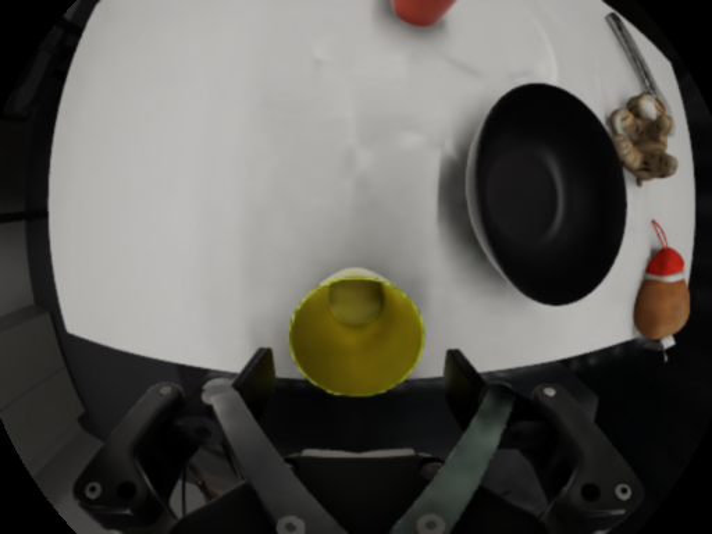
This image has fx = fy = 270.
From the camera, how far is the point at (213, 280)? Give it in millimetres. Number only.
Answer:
225
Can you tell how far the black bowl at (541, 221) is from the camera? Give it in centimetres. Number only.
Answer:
21.3
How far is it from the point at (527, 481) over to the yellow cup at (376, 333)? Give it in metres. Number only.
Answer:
0.352
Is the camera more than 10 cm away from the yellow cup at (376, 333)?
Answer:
Yes
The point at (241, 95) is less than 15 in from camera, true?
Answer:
Yes
